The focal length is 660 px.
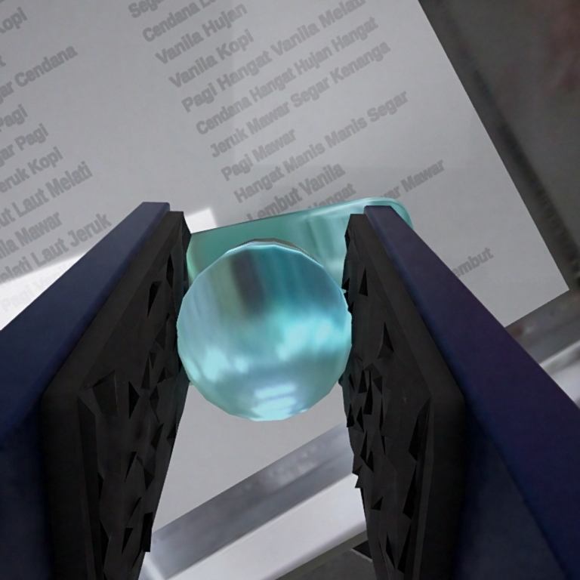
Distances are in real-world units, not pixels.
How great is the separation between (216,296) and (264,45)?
15.2 centimetres

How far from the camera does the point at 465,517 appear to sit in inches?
1.58

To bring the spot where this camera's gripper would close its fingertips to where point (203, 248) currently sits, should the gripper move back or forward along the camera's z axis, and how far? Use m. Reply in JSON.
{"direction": "forward", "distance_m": 0.020}

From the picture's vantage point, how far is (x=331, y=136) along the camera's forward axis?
21.1 centimetres

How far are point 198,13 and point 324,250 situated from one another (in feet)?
0.42

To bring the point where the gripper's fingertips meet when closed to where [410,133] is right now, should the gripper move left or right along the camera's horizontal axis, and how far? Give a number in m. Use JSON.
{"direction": "right", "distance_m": 0.042}

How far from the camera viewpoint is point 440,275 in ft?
0.20

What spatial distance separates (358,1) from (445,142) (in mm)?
51

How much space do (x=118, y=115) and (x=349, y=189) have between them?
7.7 cm

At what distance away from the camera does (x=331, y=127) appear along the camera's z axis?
0.690ft

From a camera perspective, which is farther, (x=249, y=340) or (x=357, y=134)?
(x=357, y=134)

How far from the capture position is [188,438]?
0.22 metres

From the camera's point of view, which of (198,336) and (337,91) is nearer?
(198,336)

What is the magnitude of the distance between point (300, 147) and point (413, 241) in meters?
0.14

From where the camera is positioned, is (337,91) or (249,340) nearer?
(249,340)

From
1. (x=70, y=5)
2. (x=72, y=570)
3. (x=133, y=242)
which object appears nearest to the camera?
(x=72, y=570)

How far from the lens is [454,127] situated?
211 mm

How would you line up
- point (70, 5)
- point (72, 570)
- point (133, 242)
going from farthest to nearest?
point (70, 5) → point (133, 242) → point (72, 570)

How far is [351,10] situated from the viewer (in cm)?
20.6

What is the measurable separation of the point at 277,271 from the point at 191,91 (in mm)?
148

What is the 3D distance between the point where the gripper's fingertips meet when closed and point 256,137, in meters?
0.13

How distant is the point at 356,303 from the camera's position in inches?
3.00

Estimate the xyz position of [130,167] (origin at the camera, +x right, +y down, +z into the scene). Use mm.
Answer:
(-51, -39, 211)

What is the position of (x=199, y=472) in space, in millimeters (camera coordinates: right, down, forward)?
(-30, 61, 223)

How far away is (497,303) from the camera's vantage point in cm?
21.7

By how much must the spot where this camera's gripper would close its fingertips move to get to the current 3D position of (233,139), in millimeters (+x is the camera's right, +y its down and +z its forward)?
(-15, -49, 119)

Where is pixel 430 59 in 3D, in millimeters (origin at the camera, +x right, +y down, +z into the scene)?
(44, -73, 208)
